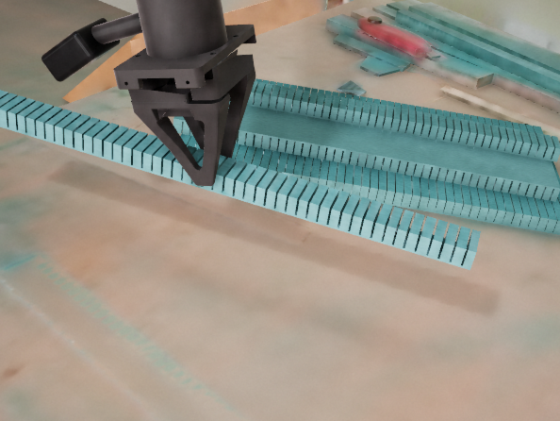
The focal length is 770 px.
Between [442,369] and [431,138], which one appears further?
[431,138]

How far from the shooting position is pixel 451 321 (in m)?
0.620

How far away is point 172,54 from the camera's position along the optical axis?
0.510 meters

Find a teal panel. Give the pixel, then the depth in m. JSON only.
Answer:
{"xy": [491, 172], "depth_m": 0.768}

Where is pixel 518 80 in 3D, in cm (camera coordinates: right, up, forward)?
(32.2, 17.6, 102.5)

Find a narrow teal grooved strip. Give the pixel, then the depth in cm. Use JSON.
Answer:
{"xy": [24, 123], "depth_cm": 59.8}

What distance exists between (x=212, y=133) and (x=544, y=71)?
2.140ft

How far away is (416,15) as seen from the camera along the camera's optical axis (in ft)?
3.753

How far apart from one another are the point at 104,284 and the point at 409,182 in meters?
0.322

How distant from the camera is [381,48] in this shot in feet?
3.565

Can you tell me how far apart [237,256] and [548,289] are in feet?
0.906

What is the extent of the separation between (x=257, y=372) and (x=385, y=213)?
145 mm

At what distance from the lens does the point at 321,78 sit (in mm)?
985

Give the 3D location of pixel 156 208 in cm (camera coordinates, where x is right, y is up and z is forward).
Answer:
(-11.2, 0.2, 69.8)

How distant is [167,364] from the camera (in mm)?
543

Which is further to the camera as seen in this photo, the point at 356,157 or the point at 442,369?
the point at 356,157

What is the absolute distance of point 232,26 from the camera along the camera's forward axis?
56.7 cm

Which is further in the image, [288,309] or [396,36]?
[396,36]

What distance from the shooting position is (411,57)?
1.062 metres
